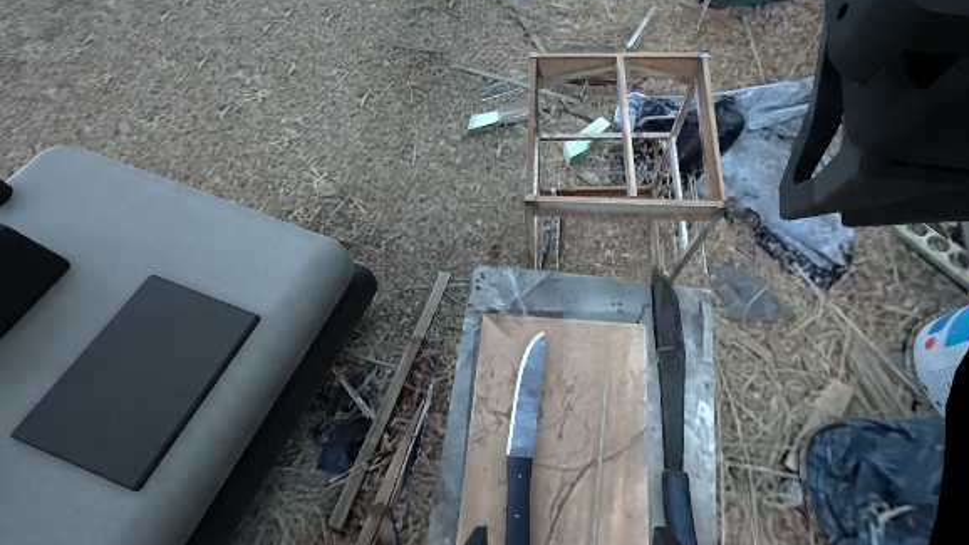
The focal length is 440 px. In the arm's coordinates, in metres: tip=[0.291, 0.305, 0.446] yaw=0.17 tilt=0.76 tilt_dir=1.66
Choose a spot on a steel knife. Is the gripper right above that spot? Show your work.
Steel knife: at (517, 503)
Spot straight below the gripper: (519, 514)
Error right in the image ≈ -0.002 m
Error up in the image ≈ 0.010 m
Image right, in the arm's axes = (cos(yaw), sin(yaw)) = (cos(0.17), sin(0.17)) = (0.986, 0.169)
Image up, in the arm's axes = (-sin(yaw), cos(yaw)) = (-0.169, 0.986)
Move = error right × image right + error up × image up = -0.002 × (0.986, 0.169) + 0.010 × (-0.169, 0.986) = (-0.004, 0.010) m
Target = tip + move = (0.291, 0.305) + (-0.004, 0.010) = (0.287, 0.315) m
Length of the move = √((-0.004)² + 0.010²) = 0.011 m
Lined up (within 0.02 m)? 0.011 < 0.02, so yes
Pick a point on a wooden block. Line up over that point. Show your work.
Wooden block: at (577, 349)
Spot straight below the gripper: (519, 514)
Error right in the image ≈ 0.062 m
Error up in the image ≈ 0.167 m
Image right, in the arm's axes = (cos(yaw), sin(yaw)) = (cos(0.17), sin(0.17)) = (0.986, 0.169)
Image up, in the arm's axes = (-sin(yaw), cos(yaw)) = (-0.169, 0.986)
Move = error right × image right + error up × image up = 0.062 × (0.986, 0.169) + 0.167 × (-0.169, 0.986) = (0.033, 0.175) m
Target = tip + move = (0.291, 0.305) + (0.033, 0.175) = (0.324, 0.480) m
Length of the move = √(0.033² + 0.175²) = 0.178 m
Lined up to begin with (within 0.02 m)? 0.178 ≥ 0.02, so no
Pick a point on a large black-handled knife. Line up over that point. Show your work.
Large black-handled knife: at (681, 520)
Spot straight below the gripper: (519, 514)
Error right in the image ≈ 0.168 m
Error up in the image ≈ -0.007 m
Image right, in the arm's axes = (cos(yaw), sin(yaw)) = (cos(0.17), sin(0.17)) = (0.986, 0.169)
Image up, in the arm's axes = (-sin(yaw), cos(yaw)) = (-0.169, 0.986)
Move = error right × image right + error up × image up = 0.168 × (0.986, 0.169) + (-0.007) × (-0.169, 0.986) = (0.167, 0.021) m
Target = tip + move = (0.291, 0.305) + (0.167, 0.021) = (0.458, 0.326) m
Length of the move = √(0.167² + 0.021²) = 0.168 m
Lined up to begin with (within 0.02 m)? 0.168 ≥ 0.02, so no
